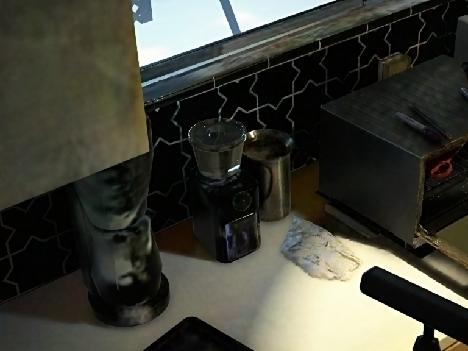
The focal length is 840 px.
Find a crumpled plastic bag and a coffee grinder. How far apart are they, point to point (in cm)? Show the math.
Crumpled plastic bag: at (320, 252), depth ≈ 182.4 cm
Coffee grinder: at (212, 143), depth ≈ 174.4 cm
Offset in the image plane ≈ 32.9 cm
Depth offset = 182.4 − 174.4 = 8.0 cm
Total distance = √(offset in the image plane² + depth offset²) = √(32.9² + 8.0²) = 33.9 cm
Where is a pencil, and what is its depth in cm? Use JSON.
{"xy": [437, 127], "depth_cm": 176.2}
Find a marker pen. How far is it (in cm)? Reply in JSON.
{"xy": [402, 117], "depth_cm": 179.3}
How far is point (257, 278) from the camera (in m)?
1.779
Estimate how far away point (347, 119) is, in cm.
182.1
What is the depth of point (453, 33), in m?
2.287
